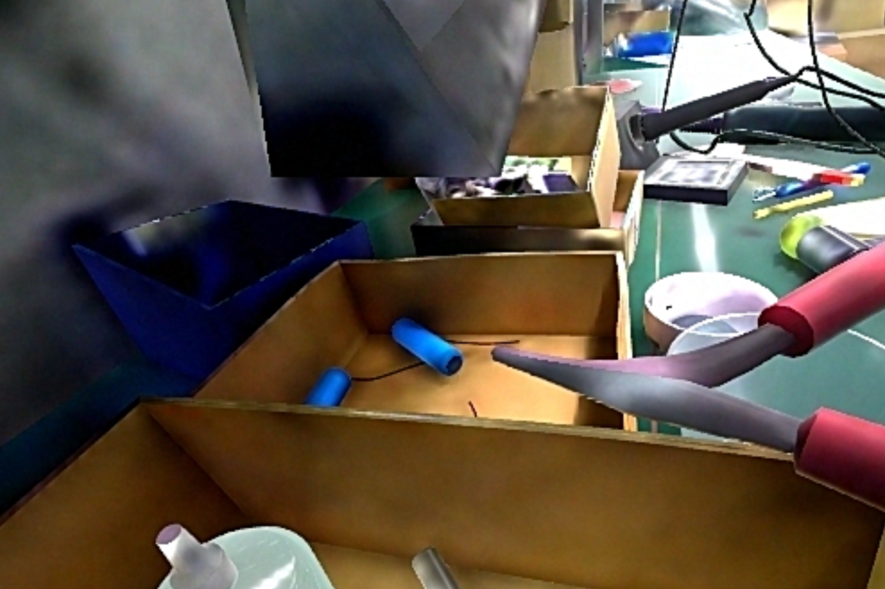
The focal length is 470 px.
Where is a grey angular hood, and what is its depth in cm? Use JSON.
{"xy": [418, 83], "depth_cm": 20.9}
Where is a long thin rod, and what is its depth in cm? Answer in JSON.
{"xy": [445, 584], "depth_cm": 13.4}
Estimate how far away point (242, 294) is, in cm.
25.6
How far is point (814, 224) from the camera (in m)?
0.306
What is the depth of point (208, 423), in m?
0.162
